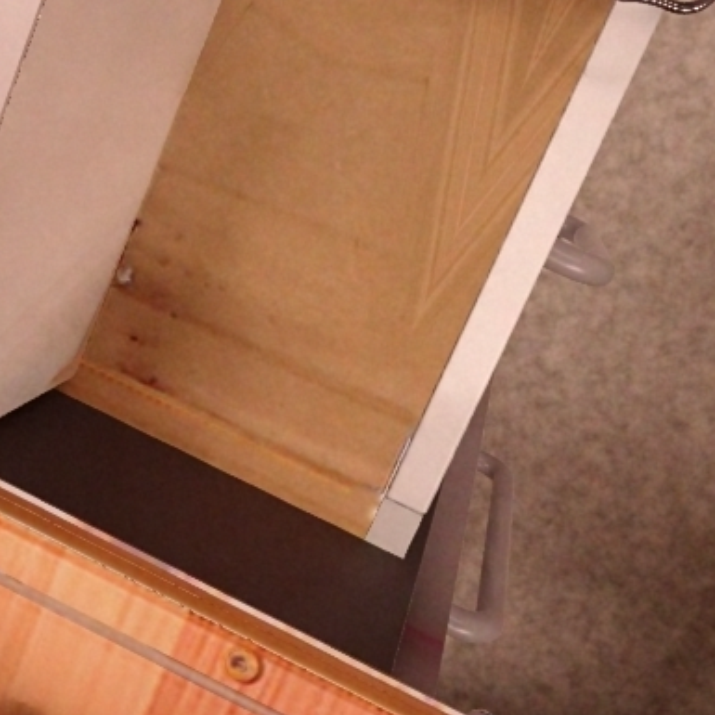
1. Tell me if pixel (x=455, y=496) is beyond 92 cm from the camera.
nope
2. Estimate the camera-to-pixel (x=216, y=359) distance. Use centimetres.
30.8
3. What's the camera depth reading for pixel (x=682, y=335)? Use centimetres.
72.7
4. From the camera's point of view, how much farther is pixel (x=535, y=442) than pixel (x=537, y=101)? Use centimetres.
48.1
